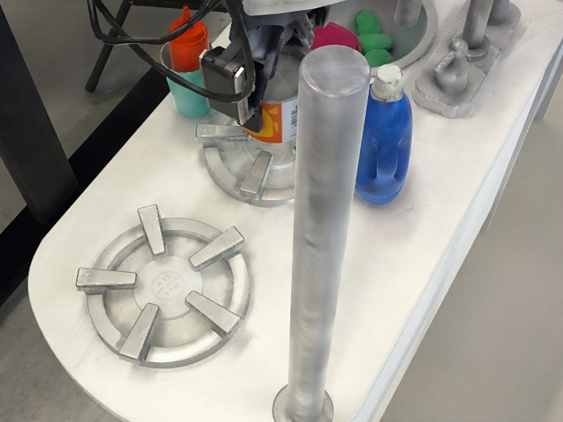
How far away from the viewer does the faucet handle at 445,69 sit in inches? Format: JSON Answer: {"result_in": 27.2}
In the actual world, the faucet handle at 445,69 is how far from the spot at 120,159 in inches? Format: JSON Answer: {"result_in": 12.0}
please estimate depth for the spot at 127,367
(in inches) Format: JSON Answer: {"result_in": 22.9}
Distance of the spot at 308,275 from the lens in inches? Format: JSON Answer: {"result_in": 14.4}
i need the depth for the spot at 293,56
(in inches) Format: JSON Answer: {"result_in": 24.9}
